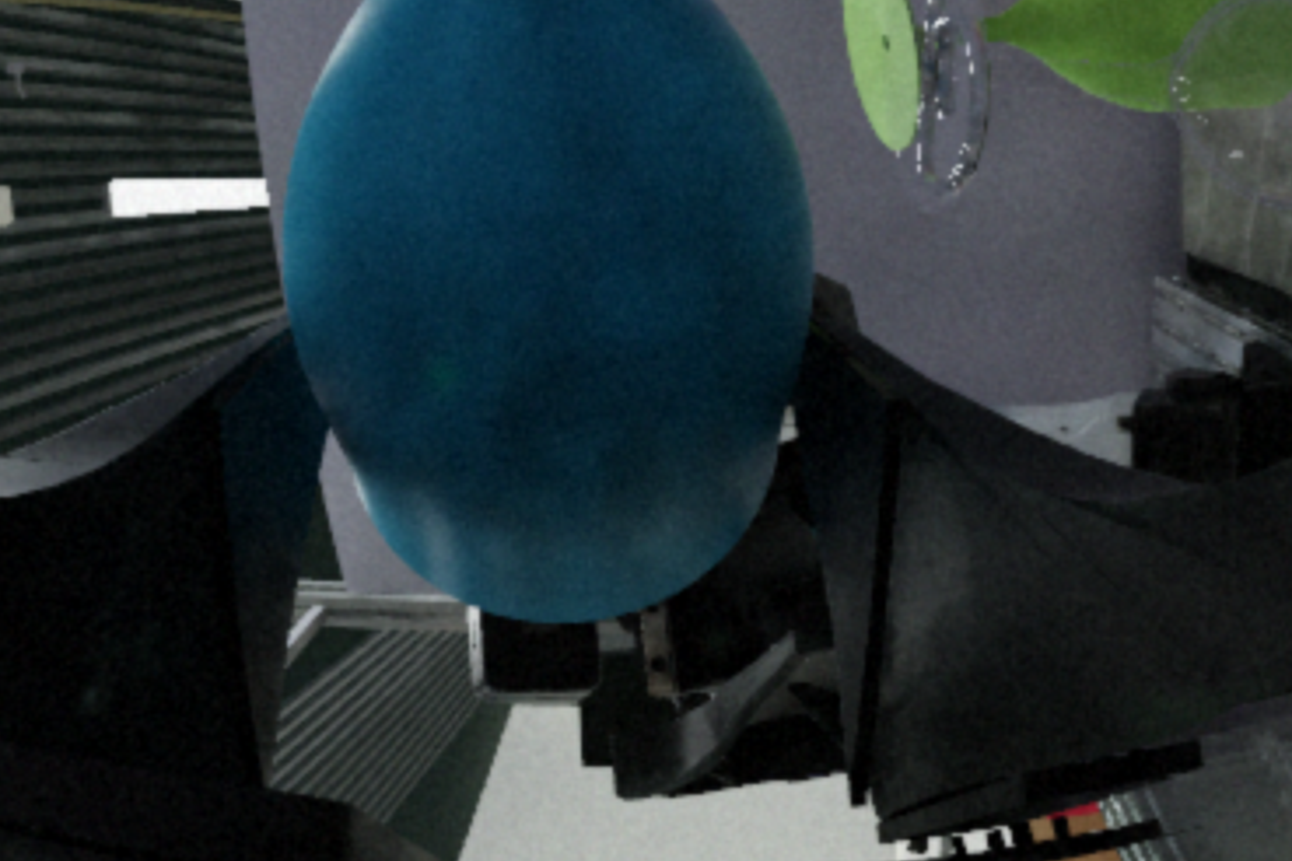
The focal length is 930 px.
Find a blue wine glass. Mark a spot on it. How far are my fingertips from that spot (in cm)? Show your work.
Where the fingertips would meet: pixel (560, 298), depth ≈ 14.2 cm
Blue wine glass: pixel (600, 341), depth ≈ 9.8 cm
Forward = object depth - fingertip depth = 9.8 - 14.2 = -4.4 cm
Right of the fingertips ≈ 0.7 cm
Down from the fingertips ≈ 0.7 cm
Straight-line distance = √(forward² + right² + down²) = √((-4.4)² + 0.7² + 0.7²) = 4.5 cm
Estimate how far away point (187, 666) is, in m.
0.098
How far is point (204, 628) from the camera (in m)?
0.103
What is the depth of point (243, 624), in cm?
11.0
